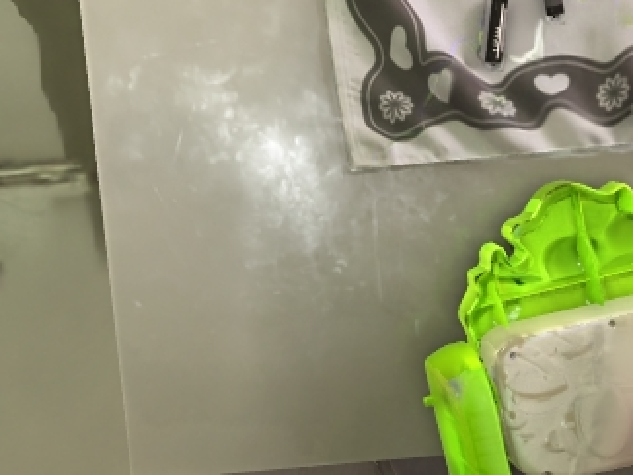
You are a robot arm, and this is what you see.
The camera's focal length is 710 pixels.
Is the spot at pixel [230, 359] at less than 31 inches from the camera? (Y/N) Y
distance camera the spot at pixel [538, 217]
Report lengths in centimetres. 53.2 centimetres
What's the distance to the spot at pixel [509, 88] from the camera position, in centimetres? 51.4 centimetres
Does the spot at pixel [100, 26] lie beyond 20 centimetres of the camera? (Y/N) Y
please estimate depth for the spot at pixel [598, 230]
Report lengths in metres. 0.543 metres
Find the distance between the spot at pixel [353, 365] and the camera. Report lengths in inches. 21.5 inches
